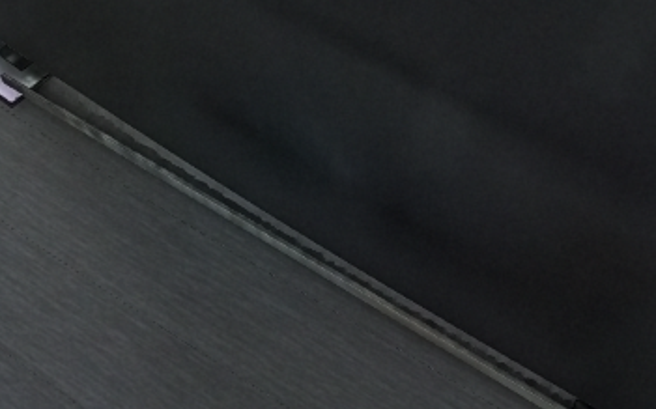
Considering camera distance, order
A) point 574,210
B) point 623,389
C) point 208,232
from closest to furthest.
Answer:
point 574,210, point 623,389, point 208,232

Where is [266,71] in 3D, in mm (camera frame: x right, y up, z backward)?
(-39, 84, -609)

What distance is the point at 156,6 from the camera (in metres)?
0.640

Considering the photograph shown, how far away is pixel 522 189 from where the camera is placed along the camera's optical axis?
0.532 meters

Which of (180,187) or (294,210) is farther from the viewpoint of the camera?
(180,187)

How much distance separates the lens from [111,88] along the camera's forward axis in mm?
782

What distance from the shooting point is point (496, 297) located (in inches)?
24.90

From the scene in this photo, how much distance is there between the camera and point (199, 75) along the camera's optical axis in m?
0.669

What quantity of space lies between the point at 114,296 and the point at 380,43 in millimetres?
322

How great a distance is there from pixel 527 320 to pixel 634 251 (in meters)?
0.131

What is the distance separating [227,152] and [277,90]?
12.1 cm

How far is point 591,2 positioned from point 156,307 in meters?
0.426

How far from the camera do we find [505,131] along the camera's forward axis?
50.5 centimetres

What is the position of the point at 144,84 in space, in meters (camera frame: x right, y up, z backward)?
(-0.139, 0.091, -0.735)

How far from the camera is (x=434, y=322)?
709 mm

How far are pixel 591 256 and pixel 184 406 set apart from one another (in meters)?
0.304

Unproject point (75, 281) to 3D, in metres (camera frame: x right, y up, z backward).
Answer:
(-0.191, -0.058, -0.736)

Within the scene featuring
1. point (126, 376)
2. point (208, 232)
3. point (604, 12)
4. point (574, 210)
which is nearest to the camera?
point (604, 12)

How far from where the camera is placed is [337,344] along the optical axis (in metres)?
0.701

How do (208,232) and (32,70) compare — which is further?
(32,70)

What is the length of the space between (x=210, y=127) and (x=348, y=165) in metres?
0.137

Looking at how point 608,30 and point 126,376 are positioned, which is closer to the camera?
point 608,30

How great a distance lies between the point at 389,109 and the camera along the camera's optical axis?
0.555 meters
